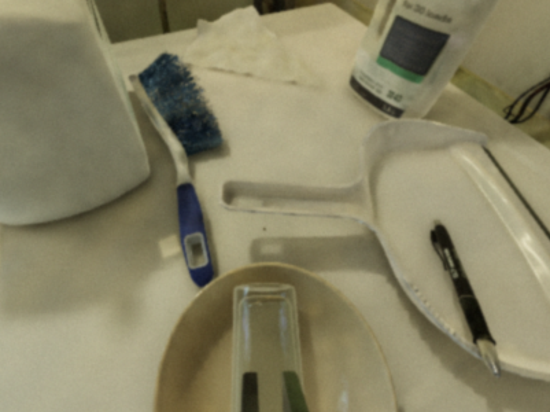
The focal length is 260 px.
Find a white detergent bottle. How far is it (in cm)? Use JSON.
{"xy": [429, 26], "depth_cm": 27.0}
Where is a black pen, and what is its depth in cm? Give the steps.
Position in the image: (456, 271)
Endpoints: (433, 223), (499, 377)
Span in the image = sqrt((499 - 433)^2 + (377 - 223)^2) = 168 px
Real span: about 13.4 cm
Distance = focal length * real span / span in the image = 260 * 13.4 / 168 = 20.7 cm
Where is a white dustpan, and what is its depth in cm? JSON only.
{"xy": [535, 283], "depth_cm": 23.3}
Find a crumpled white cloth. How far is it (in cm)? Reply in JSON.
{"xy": [217, 41], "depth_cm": 46.9}
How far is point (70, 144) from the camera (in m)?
0.203
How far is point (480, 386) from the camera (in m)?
0.192
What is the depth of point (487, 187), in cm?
28.8
